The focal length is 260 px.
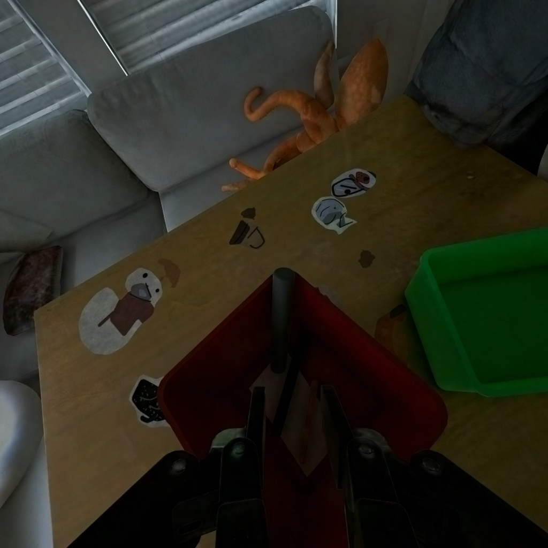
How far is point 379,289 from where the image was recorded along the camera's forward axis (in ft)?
0.883

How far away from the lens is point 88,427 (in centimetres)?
27.1

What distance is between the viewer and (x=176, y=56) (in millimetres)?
878

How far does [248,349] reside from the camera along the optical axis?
23.3cm

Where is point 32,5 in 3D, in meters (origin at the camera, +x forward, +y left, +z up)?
(0.769, 0.717, 0.797)

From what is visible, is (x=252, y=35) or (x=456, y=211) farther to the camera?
(x=252, y=35)

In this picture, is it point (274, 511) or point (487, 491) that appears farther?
point (274, 511)

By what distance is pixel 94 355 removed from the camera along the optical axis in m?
0.304

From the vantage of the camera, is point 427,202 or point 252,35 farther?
point 252,35

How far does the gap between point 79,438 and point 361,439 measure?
0.313 metres

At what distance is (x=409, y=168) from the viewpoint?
0.324 meters

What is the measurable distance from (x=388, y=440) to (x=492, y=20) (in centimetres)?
40.7

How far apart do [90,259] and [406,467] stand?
1.292 m

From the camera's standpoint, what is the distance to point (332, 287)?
0.920ft

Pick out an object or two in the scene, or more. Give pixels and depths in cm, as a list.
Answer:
- thick cylindrical rod [278,327]: 20.6 cm
- dark rod [282,416]: 22.6 cm
- thin reddish rod [303,448]: 21.6 cm

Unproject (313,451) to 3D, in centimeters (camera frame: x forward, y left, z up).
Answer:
(22.0, -3.3, -15.0)

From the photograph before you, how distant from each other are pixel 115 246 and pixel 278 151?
30.51 inches

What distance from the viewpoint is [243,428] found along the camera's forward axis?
0.104 m
